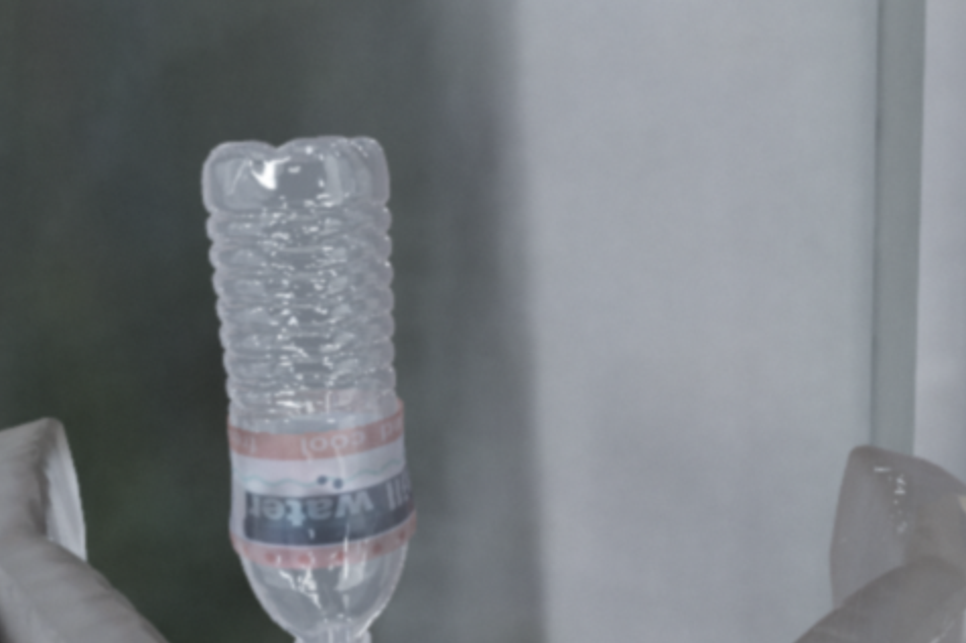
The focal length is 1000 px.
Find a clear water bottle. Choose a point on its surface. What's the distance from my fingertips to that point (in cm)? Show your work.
Where the fingertips would meet: at (461, 486), depth ≈ 16.4 cm
Clear water bottle: at (303, 341), depth ≈ 32.6 cm
Forward = object depth − fingertip depth = 32.6 − 16.4 = 16.2 cm
Right of the fingertips ≈ -5.2 cm
Down from the fingertips ≈ -2.5 cm
Straight-line distance = √(forward² + right² + down²) = √(16.2² + (-5.2)² + (-2.5)²) = 17.2 cm
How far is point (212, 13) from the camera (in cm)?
37.7
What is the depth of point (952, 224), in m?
0.23
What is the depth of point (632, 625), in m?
0.38
